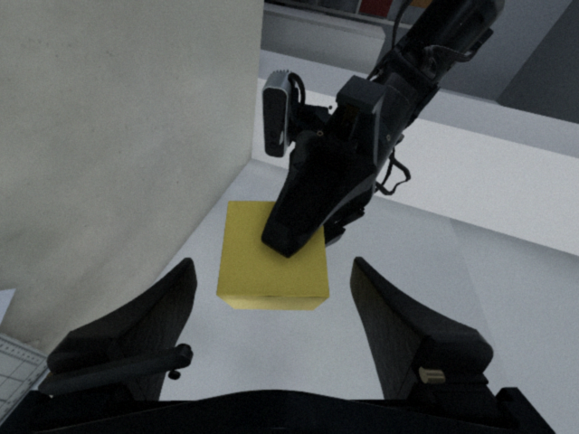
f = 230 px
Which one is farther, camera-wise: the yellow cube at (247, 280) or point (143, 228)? point (143, 228)
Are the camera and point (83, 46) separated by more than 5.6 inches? yes
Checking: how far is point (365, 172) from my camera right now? 5.3 inches
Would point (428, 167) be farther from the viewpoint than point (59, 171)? yes
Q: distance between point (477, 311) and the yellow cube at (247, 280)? 33.9 inches
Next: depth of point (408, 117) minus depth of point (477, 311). -19.7 inches
